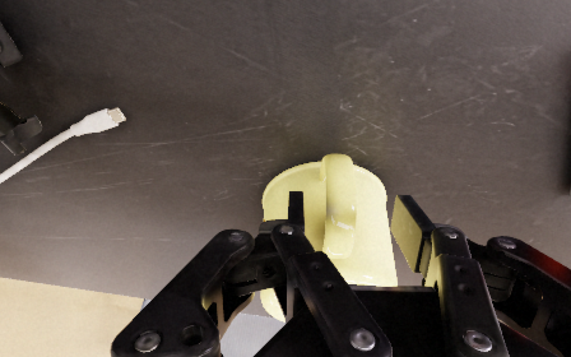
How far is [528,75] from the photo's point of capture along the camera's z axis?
0.169 metres

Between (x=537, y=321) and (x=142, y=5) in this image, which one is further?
(x=142, y=5)

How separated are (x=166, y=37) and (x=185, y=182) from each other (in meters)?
0.111

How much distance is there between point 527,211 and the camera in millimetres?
259

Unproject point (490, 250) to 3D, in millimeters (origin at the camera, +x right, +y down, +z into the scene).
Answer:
(74, 26, 115)

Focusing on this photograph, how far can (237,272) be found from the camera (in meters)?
0.115

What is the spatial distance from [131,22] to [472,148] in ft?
0.675

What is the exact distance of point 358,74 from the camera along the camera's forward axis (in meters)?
0.173

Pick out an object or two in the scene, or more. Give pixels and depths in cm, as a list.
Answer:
- white usb cables (97, 125): 19.8 cm

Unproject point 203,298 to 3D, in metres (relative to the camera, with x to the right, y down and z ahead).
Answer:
(-0.022, 0.033, 0.089)

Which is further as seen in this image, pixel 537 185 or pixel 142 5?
pixel 537 185

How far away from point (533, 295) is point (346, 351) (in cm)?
8.7

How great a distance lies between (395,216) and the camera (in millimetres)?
163

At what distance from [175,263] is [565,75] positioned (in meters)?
0.348

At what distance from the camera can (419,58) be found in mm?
164

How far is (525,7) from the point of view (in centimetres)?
14.5

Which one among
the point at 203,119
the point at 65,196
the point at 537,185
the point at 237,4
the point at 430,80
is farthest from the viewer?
the point at 65,196

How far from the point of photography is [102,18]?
0.156 m
